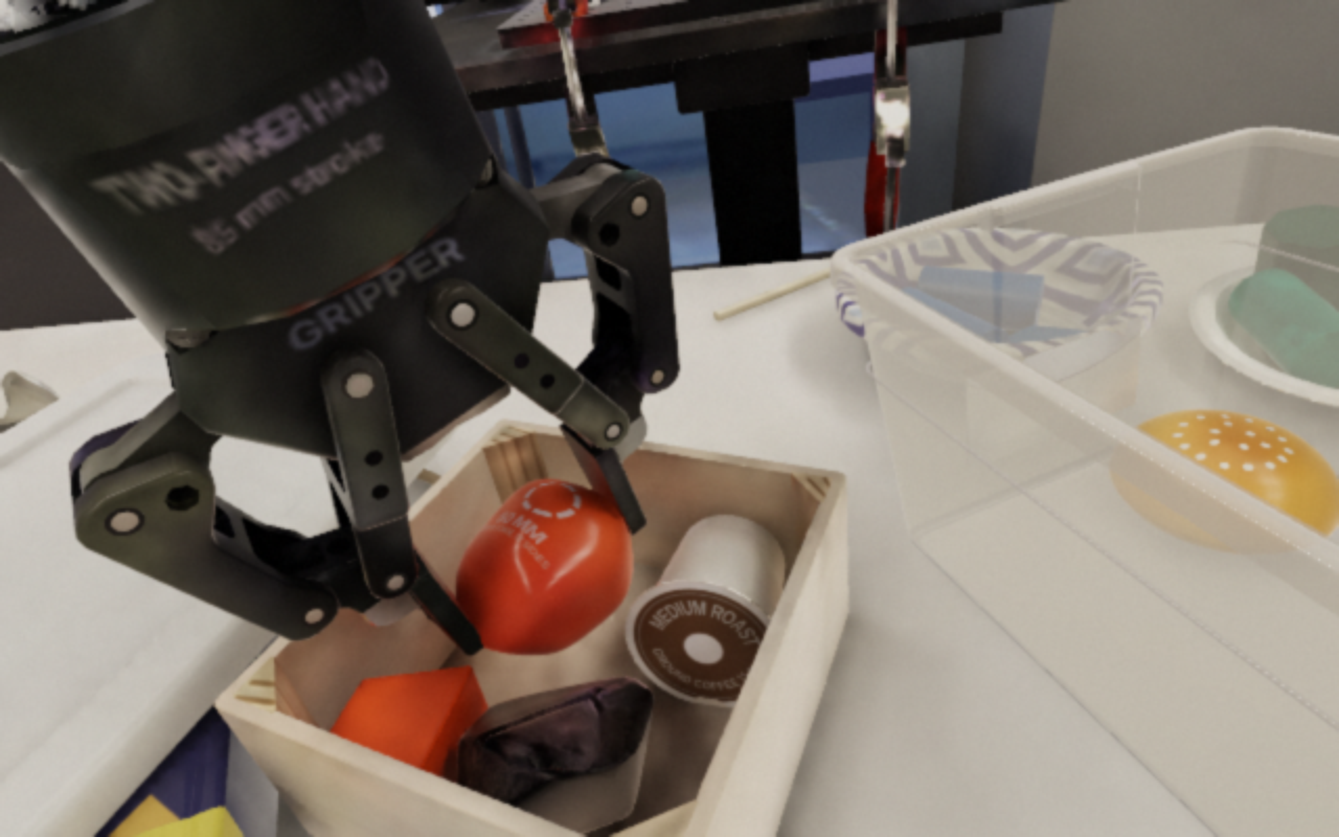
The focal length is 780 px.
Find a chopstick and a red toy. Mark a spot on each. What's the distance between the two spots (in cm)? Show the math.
Chopstick: pixel (745, 302), depth ~ 47.4 cm
Red toy: pixel (545, 576), depth ~ 21.0 cm
Offset across the image ~ 13.9 cm
Depth offset = 47.4 - 21.0 = 26.4 cm
Total distance = sqrt(offset across the image**2 + depth offset**2) = sqrt(13.9**2 + 26.4**2) = 29.8 cm
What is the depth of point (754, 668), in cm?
18.5
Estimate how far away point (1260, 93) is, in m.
1.395
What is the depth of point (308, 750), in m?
0.185
